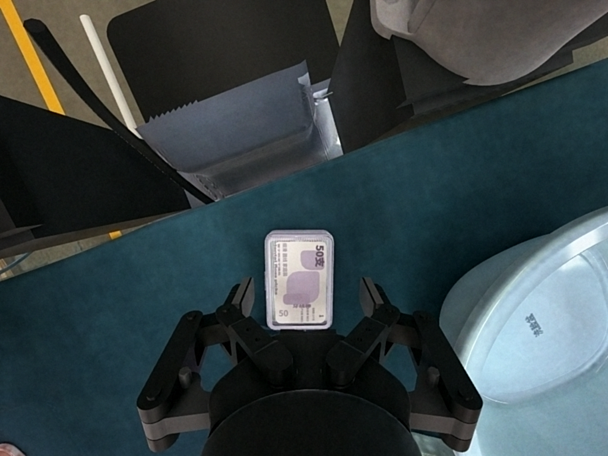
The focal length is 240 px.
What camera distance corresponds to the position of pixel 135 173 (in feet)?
1.260

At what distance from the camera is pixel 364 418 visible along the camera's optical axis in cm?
6.6

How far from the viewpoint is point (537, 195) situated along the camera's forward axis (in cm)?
22.0

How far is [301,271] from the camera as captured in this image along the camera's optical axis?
0.657 ft

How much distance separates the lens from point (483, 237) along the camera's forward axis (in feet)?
0.739

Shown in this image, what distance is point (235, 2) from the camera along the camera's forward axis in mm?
672

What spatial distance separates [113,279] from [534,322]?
1.345 feet

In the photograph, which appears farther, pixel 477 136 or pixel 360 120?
pixel 360 120

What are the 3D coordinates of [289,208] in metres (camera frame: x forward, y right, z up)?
(0.217, -0.013, 0.018)

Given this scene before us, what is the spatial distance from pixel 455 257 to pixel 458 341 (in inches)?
3.70

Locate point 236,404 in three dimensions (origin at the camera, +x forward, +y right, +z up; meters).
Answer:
(0.093, -0.026, -0.069)

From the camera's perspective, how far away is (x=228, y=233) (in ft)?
0.720

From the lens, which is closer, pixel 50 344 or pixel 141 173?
pixel 50 344

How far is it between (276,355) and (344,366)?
29 mm

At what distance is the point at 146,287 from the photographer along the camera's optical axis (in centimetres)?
22.7

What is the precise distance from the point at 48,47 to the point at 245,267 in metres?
0.270

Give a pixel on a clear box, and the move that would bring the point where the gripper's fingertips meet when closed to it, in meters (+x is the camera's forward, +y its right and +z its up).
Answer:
(301, 293), offset (0.005, -0.005, -0.009)

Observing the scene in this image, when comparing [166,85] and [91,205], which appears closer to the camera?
[91,205]
